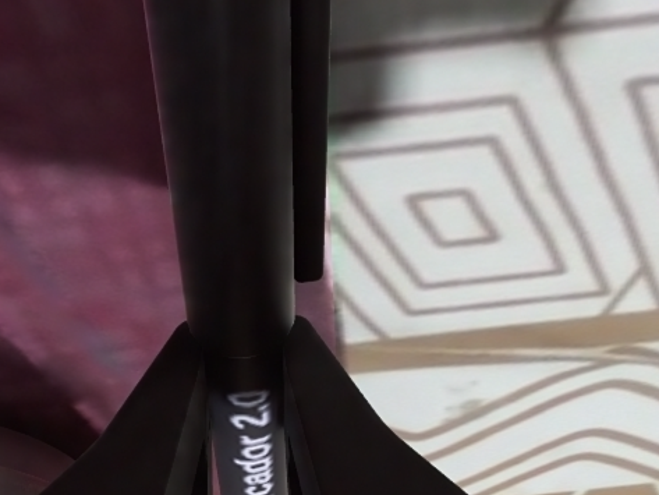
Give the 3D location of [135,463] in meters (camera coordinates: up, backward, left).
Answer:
(-0.018, -0.077, 0.016)

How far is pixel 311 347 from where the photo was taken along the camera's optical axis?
0.339ft

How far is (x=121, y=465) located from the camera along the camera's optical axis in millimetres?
77

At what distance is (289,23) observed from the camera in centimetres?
7.5

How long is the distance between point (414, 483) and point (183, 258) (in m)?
0.034

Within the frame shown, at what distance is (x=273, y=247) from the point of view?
0.300 feet

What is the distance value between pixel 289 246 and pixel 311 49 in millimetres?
23

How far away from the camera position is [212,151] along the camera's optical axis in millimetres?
79

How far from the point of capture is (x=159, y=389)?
0.304 ft

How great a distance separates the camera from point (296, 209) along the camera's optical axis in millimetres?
94

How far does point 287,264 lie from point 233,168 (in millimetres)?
18

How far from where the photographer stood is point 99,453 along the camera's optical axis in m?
0.079

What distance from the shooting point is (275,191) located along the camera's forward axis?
0.282 ft

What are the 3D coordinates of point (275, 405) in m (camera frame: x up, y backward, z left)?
(-0.019, -0.115, 0.007)

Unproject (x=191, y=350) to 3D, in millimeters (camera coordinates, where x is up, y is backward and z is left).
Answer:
(-12, -103, 16)

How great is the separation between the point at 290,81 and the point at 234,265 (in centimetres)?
2.0
